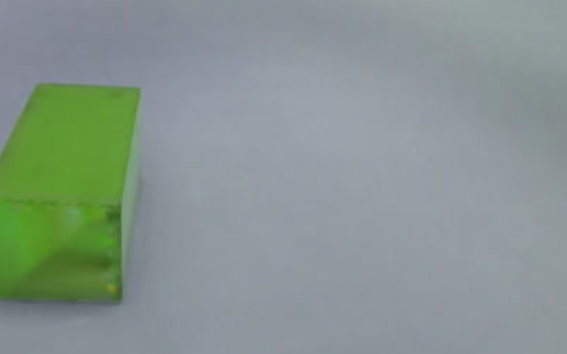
- What's the depth of the green block near <47, 207> in this frame?
A) 385 mm
B) 178 mm
- B
- distance from camera to the surface at <23, 177>?
A) 368 mm
B) 737 mm
C) 184 mm
- C
- what depth is the surface at <110, 251> at
A) 407 mm
B) 275 mm
C) 185 mm
D) 604 mm
- C
